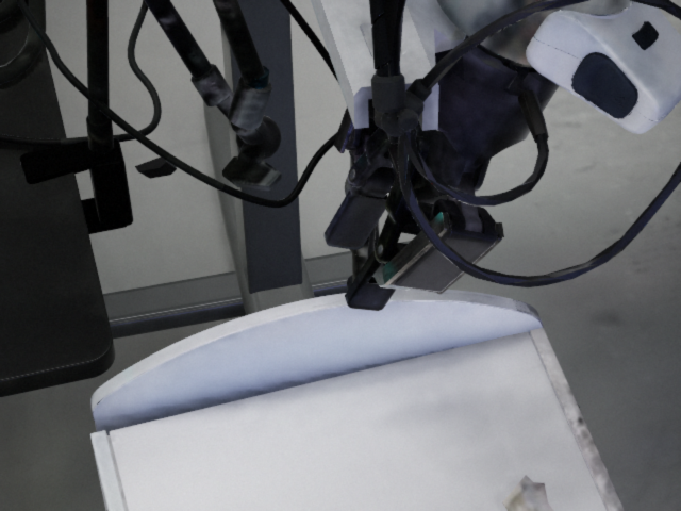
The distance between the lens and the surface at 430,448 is 41.6 in.
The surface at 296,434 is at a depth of 41.9 in.
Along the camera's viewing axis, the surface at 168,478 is 41.2 in out.
